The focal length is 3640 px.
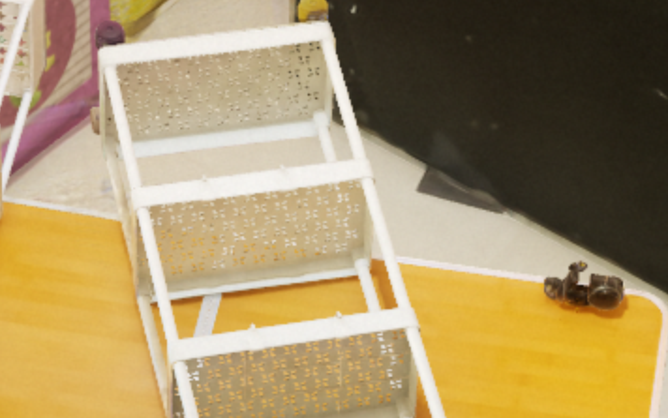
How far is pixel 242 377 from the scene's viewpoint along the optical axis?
4580mm

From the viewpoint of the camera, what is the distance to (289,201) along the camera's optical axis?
4.760 m

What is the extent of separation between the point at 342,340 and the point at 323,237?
11.23 inches

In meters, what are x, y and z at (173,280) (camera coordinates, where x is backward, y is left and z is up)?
(-4.820, 0.213, -0.094)

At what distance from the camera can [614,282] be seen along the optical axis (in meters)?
4.790

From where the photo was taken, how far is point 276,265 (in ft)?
15.888

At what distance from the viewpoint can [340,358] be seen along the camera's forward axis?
15.068 feet

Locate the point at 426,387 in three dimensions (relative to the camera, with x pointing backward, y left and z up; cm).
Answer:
(-446.8, -11.4, -21.9)

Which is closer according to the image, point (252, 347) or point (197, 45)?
point (252, 347)

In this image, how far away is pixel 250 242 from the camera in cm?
480.0

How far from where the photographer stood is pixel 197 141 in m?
4.996

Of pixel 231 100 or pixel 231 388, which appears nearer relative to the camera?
pixel 231 388

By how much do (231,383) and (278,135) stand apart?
535mm

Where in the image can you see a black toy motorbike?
(601,285)

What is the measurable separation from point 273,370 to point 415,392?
0.189 m

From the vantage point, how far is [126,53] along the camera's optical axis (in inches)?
190.74

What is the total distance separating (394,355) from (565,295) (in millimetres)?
303
